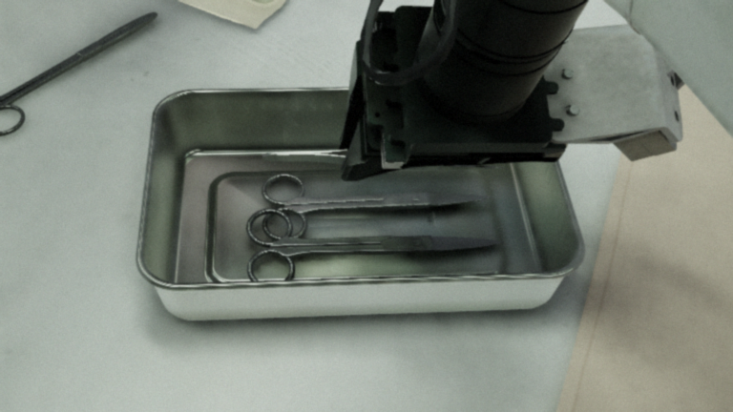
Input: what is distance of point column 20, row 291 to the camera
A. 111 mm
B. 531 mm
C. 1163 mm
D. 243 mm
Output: B.
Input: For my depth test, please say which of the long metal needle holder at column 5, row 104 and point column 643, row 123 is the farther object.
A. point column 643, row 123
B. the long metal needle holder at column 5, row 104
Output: B.
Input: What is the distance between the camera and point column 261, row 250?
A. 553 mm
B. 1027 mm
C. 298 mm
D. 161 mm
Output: A.
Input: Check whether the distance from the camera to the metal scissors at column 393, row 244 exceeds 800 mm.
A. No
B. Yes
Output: A.
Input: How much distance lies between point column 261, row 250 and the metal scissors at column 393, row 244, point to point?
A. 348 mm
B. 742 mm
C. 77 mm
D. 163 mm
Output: C.
